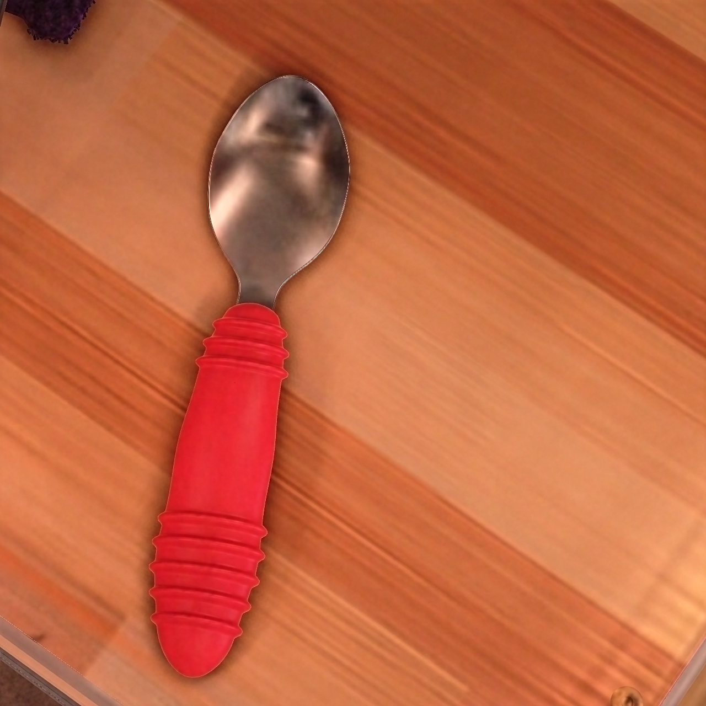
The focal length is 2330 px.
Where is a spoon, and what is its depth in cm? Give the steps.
Position in the image: (206, 538)
Edge pixels: (196, 677), (296, 75)
Size in pixels = sqrt((296 - 196)^2 + (677 - 75)^2) = 610 px
Actual size ≈ 13.6 cm
Depth = focal length * actual size / size in pixels = 2330 * 13.6 / 610 = 51.9 cm
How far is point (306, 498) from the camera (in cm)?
50.4
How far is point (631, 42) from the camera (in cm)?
53.6
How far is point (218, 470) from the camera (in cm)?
48.8
